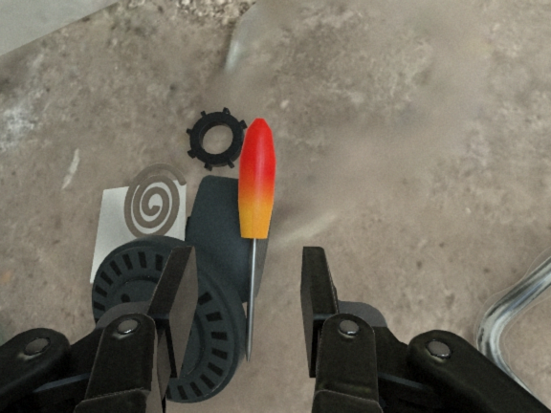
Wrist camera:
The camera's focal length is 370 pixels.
In the comparison between the red yellow screwdriver handle seen at 251,208 and the grey mosquito coil seen at 170,167, the closer to the camera is the red yellow screwdriver handle.
Seen from the camera, the point at 327,361 lies at a depth of 0.075 m.
From where the picture was taken, the point at 170,197 is about 0.276 m away.
Between the point at 498,397 and the point at 265,255, the one more in the foreground is the point at 498,397.
